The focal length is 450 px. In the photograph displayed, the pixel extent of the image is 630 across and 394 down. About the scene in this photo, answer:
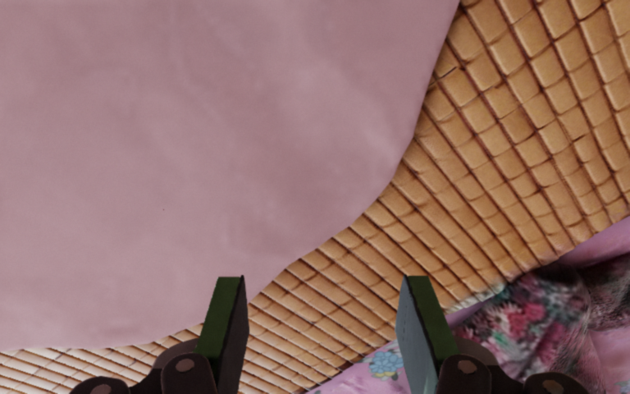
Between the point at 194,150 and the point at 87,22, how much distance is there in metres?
0.12

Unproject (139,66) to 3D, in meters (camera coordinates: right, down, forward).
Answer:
(-0.129, -0.096, 0.329)

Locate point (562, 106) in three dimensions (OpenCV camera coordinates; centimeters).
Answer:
(22.0, -8.1, 39.8)

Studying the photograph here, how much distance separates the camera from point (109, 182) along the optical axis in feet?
1.27

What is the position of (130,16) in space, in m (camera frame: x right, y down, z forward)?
(-0.126, -0.123, 0.305)

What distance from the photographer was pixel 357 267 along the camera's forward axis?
0.51m

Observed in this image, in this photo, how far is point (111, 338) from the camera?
50.5 cm

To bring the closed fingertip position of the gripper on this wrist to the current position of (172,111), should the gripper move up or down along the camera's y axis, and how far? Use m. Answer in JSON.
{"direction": "up", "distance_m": 0.103}

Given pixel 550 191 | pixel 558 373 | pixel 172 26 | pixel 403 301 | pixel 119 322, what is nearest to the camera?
pixel 558 373

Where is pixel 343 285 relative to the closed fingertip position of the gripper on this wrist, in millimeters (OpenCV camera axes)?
(30, 67, 364)

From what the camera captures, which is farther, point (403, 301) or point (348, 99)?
point (348, 99)

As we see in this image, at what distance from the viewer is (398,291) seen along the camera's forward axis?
54.6 centimetres

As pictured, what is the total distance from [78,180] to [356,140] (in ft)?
0.79

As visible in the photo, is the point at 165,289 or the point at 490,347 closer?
the point at 165,289

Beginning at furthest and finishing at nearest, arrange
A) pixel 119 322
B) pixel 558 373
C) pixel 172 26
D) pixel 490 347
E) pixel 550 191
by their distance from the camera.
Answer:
pixel 490 347 → pixel 119 322 → pixel 550 191 → pixel 172 26 → pixel 558 373

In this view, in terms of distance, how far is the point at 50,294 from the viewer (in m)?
0.46

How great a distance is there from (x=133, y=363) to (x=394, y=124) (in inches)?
17.61

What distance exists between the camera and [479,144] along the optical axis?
0.42m

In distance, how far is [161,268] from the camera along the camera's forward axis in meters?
0.46

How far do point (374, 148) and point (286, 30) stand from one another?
127mm

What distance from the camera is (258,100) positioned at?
0.35m

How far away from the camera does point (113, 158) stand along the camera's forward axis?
0.37 meters

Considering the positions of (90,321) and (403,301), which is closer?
(403,301)

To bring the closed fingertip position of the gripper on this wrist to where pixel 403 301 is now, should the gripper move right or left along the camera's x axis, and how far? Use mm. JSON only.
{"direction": "right", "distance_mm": 27}

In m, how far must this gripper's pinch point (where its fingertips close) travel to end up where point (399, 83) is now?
0.24

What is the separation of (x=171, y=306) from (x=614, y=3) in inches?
19.33

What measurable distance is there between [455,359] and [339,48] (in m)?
0.26
